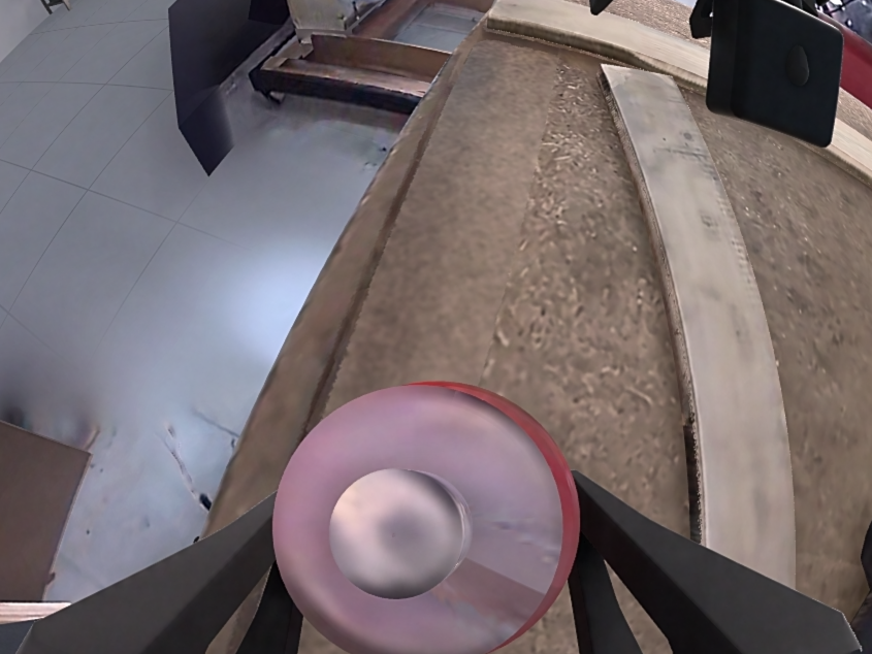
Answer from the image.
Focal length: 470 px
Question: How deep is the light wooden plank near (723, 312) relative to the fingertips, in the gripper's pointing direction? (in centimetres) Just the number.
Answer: 19

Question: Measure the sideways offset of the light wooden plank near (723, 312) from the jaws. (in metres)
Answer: right 0.21

